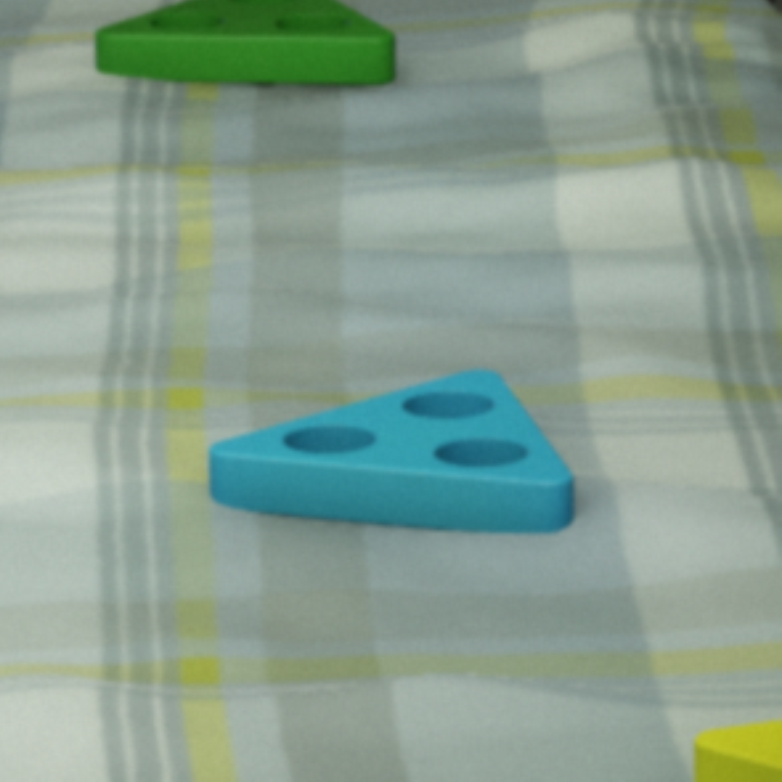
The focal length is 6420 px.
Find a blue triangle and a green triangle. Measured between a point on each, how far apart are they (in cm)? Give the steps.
Blue triangle: pixel (345, 465), depth ≈ 87.7 cm
Green triangle: pixel (290, 43), depth ≈ 110.2 cm
Difference in the image plane ≈ 6.4 cm
Depth difference = 110.2 - 87.7 = 22.5 cm
Total distance = √(difference in the image plane² + depth difference²) = √(6.4² + 22.5²) = 23.4 cm
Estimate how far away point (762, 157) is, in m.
1.033
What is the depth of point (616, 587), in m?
0.849
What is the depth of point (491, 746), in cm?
79.8
